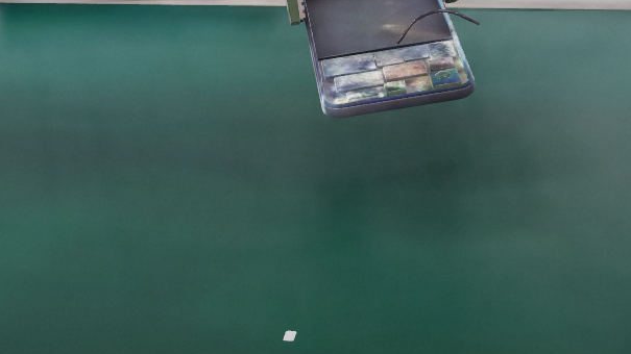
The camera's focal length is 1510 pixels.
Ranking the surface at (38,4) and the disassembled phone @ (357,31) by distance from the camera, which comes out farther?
The surface at (38,4).

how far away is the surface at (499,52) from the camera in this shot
899 millimeters.

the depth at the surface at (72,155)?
853 millimeters.

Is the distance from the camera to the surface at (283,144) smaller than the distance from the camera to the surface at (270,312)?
No.

